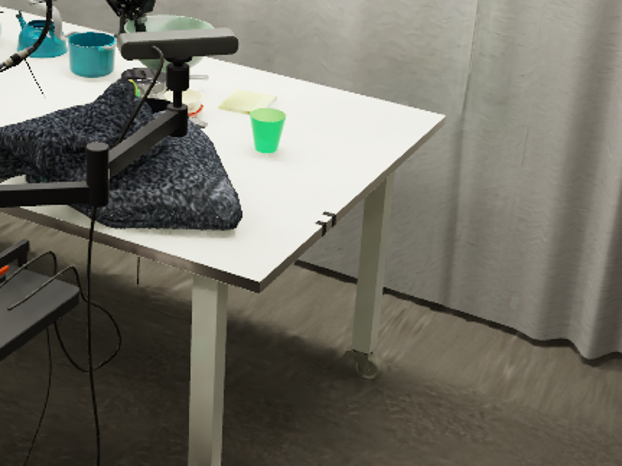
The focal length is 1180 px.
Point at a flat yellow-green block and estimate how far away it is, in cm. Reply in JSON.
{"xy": [243, 101], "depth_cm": 273.1}
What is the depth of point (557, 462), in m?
2.854
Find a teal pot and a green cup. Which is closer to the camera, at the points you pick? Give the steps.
Teal pot: at (95, 61), depth ≈ 277.6 cm
Green cup: at (270, 126), depth ≈ 246.1 cm
Depths: 246.1 < 277.6
Closer to the camera: green cup
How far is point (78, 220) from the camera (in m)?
2.165
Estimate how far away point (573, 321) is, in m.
3.285
